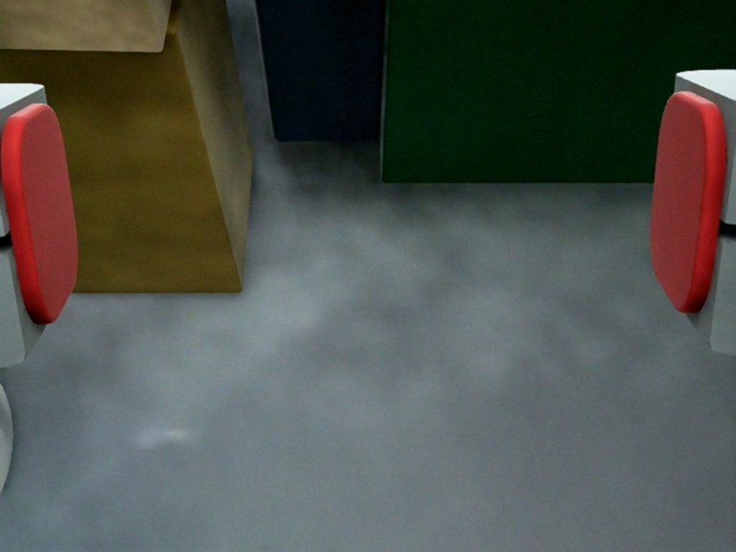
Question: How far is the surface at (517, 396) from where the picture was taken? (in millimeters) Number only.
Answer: 1094

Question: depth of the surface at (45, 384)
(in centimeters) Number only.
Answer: 109.3

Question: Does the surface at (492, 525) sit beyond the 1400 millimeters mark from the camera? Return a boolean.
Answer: False

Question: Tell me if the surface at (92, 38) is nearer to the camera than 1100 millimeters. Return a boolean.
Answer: True

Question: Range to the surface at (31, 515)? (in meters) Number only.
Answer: 1.009

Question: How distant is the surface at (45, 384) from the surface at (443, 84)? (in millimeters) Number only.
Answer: 662

